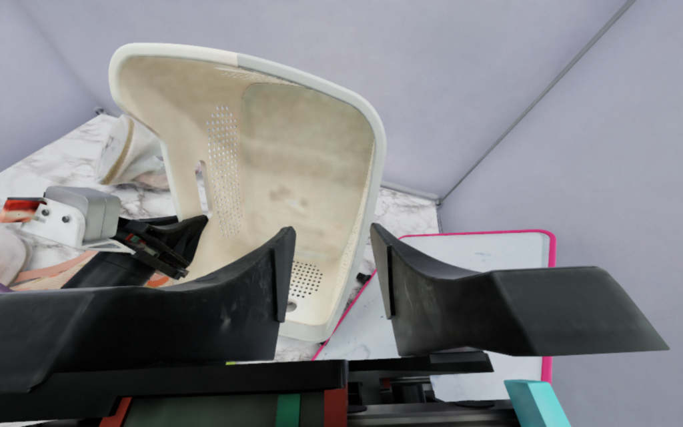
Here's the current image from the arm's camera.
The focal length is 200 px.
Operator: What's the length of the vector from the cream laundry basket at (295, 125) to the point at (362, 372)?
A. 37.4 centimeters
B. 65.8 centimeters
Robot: A
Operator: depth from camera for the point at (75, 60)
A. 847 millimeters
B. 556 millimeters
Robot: B
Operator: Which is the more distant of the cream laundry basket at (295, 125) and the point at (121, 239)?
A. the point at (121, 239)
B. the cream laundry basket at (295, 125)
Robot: B
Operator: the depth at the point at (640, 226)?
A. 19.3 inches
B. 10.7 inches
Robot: B
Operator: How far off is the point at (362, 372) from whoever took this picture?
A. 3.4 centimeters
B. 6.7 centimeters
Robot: B
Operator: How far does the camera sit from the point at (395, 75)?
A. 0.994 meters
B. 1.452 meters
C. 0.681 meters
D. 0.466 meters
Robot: D
